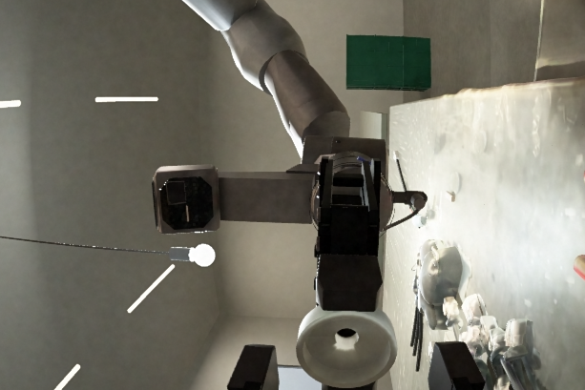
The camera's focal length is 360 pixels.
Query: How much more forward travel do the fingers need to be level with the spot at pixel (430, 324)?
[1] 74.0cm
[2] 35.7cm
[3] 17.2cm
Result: 2
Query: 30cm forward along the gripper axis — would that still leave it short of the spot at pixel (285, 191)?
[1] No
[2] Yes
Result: 1
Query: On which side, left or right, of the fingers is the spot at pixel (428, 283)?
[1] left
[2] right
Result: 2
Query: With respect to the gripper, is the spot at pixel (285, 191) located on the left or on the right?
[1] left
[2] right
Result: 1
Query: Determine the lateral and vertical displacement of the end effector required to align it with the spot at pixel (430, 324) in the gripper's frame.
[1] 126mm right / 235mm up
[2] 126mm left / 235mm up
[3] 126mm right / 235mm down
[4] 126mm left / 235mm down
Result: 3
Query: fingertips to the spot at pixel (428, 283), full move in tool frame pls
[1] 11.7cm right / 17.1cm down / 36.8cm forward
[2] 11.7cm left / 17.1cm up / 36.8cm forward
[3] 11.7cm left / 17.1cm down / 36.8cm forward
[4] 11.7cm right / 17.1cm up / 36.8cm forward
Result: 1
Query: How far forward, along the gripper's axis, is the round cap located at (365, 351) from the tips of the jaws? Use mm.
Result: 12mm
